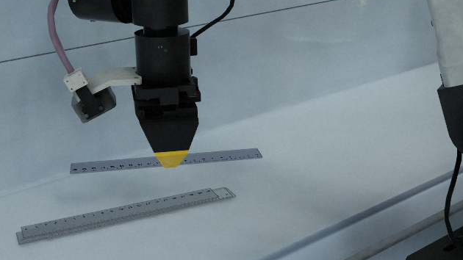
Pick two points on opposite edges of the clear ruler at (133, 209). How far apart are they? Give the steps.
Physical size ≈ 20.9 cm
Edges: (22, 233), (214, 192)
Apparent size = √((214 − 22)² + (233 − 192)²) = 196 px
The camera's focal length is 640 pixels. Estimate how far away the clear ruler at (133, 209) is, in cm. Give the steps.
Depth = focal length × physical size ÷ apparent size = 640 × 20.9 ÷ 196 = 68.2 cm
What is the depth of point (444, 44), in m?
0.49
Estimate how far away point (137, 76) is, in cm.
65.8
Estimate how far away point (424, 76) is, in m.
1.16
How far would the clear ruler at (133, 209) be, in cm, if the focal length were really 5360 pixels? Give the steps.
Depth = focal length × physical size ÷ apparent size = 5360 × 20.9 ÷ 196 = 571.6 cm
